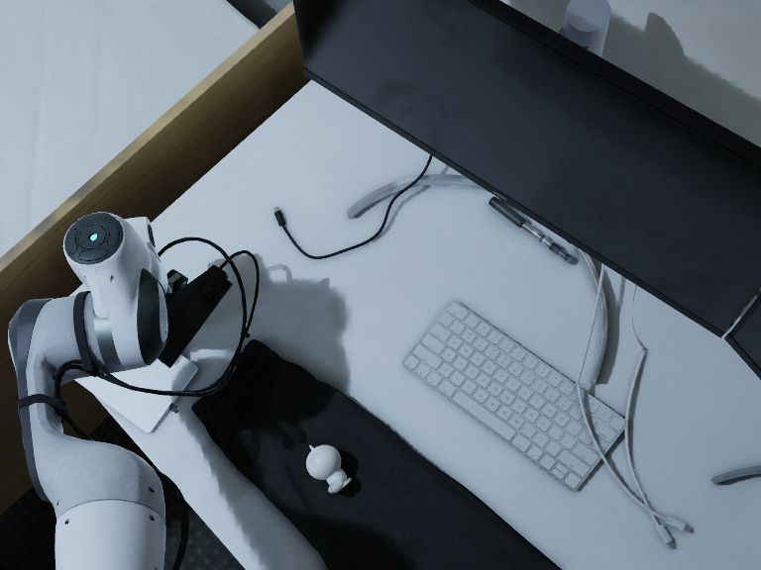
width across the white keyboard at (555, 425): 0.12 metres.
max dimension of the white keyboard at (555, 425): 0.28 metres.
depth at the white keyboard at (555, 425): 1.46 metres.
